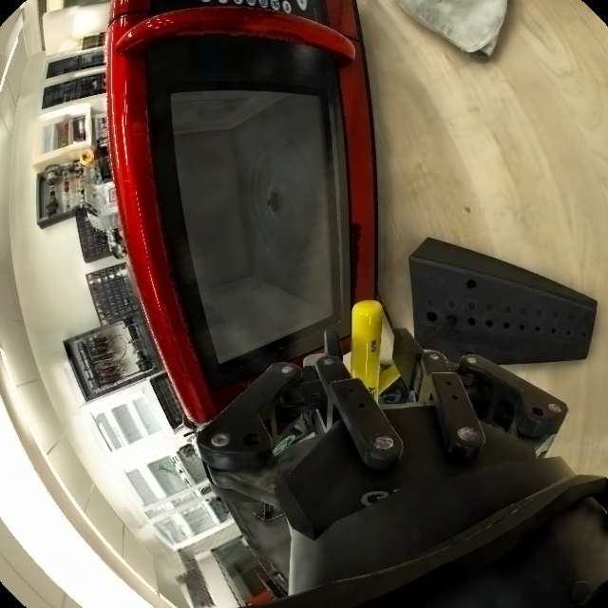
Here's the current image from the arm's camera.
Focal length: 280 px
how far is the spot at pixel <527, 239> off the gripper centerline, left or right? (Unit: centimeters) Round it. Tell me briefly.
My estimate is 17 cm right.

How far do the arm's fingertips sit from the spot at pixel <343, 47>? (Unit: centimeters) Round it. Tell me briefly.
It measures 25 cm.

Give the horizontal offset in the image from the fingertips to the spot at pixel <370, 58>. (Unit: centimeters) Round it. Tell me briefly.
Roughly 4 cm right.

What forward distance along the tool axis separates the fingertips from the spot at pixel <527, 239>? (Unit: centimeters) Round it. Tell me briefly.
About 6 cm along the axis.

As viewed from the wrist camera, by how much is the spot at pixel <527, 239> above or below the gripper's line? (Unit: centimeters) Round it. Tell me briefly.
7 cm up in the tool frame.

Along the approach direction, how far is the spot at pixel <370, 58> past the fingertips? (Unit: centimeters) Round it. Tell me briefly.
Looks like 17 cm.

